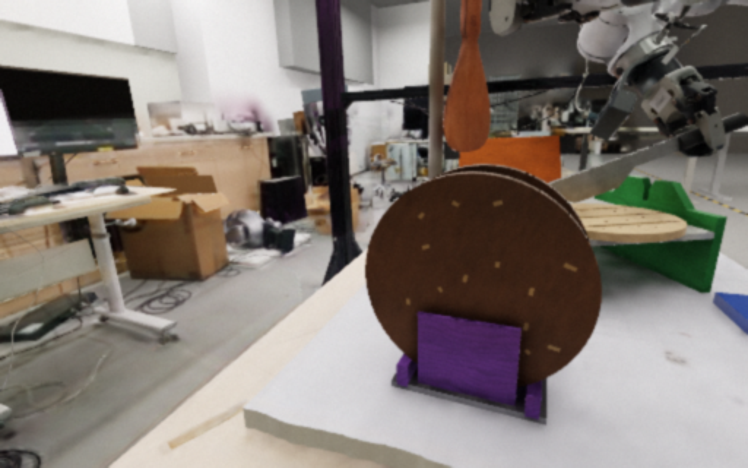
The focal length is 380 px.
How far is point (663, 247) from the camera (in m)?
0.518
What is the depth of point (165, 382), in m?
1.361
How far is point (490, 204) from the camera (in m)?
0.259
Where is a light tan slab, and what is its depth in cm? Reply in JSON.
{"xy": [601, 215], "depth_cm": 50.0}
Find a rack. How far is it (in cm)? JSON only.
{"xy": [479, 375], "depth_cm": 29.0}
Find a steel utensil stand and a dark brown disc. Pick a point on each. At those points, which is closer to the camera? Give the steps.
Steel utensil stand: pixel (439, 24), depth ~ 46.5 cm
Dark brown disc: pixel (468, 253), depth ~ 27.5 cm
Comparison: 27.5 < 46.5
Answer: dark brown disc
